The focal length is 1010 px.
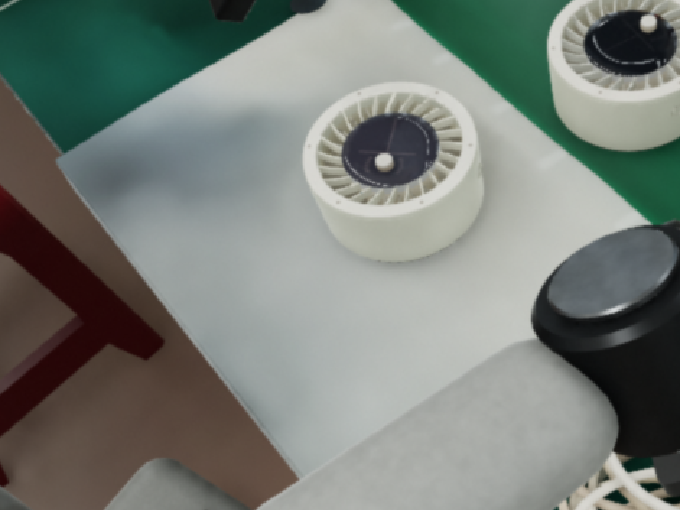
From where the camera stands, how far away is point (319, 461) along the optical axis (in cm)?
75.6

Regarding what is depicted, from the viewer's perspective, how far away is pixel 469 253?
2.735 ft

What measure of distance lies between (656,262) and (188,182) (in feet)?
2.224

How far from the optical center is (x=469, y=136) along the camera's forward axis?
2.678 ft

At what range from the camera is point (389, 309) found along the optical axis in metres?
0.820

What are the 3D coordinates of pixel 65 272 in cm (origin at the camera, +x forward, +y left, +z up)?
(158.4, 39.2, -3.0)

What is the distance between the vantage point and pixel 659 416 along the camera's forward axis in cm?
31.4

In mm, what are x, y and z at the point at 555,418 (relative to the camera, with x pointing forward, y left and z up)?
(307, -67, -51)

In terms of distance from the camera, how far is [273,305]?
0.848 meters

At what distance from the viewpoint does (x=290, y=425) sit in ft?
2.557

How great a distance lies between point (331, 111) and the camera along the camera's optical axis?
0.865 meters

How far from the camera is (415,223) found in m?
0.797

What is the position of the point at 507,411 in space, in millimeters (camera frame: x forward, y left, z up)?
(310, -52, -49)

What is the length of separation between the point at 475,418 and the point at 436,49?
0.713m
